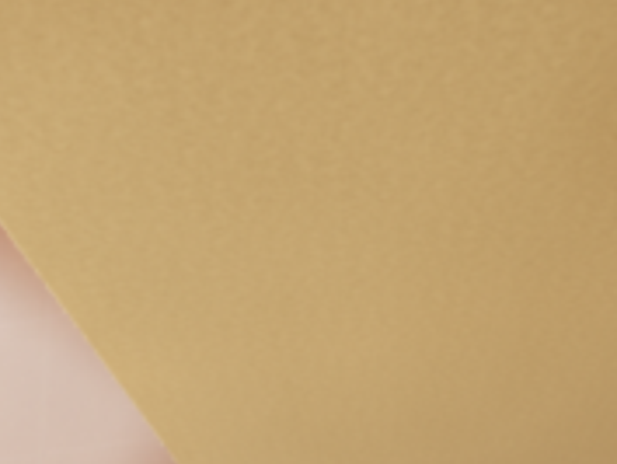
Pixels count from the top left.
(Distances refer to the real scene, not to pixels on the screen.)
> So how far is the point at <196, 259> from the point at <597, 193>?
About 20.1 cm.
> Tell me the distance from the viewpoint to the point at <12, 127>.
About 29.9 cm.
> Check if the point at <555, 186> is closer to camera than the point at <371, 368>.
Yes.
